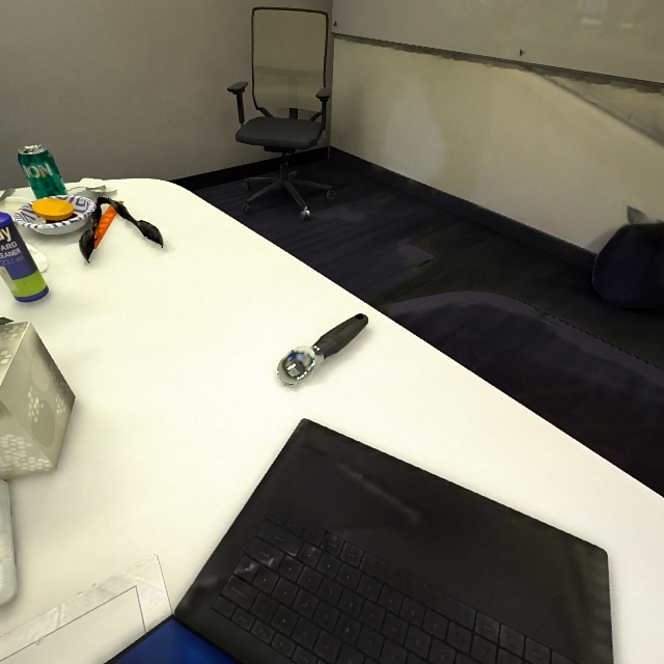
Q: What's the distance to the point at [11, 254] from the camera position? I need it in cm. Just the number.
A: 59.5
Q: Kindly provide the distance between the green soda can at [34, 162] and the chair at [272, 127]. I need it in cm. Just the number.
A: 182.4
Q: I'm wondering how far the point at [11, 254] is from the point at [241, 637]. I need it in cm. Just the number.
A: 61.9
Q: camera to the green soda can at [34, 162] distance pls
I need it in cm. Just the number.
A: 83.5
